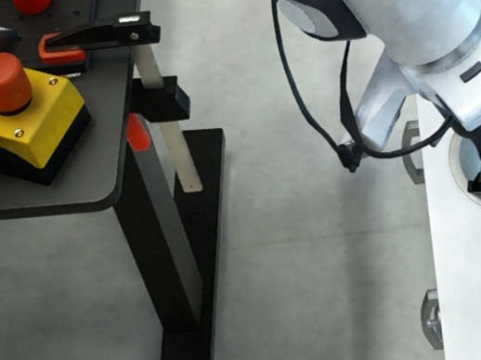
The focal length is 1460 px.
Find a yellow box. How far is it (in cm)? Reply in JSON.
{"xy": [19, 147], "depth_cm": 120.0}
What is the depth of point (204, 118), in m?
2.189
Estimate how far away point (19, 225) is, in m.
2.091
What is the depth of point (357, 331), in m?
1.957
